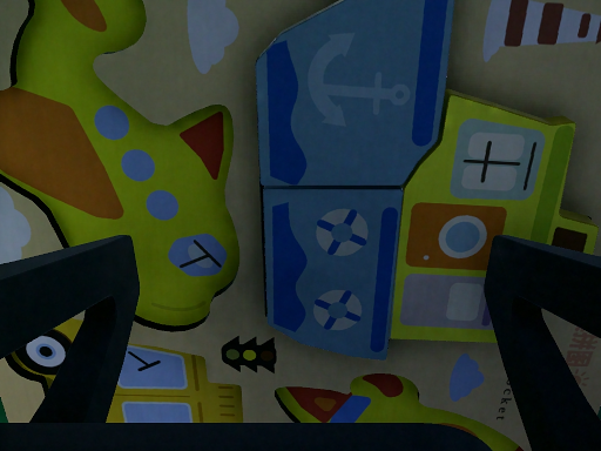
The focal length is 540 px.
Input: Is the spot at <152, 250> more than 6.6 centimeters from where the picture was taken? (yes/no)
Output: yes
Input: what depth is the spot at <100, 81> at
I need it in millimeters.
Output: about 121 millimeters
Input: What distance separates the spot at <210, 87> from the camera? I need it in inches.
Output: about 4.6 inches
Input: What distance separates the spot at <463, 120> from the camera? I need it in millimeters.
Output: about 115 millimeters
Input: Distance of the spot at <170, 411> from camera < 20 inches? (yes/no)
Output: yes
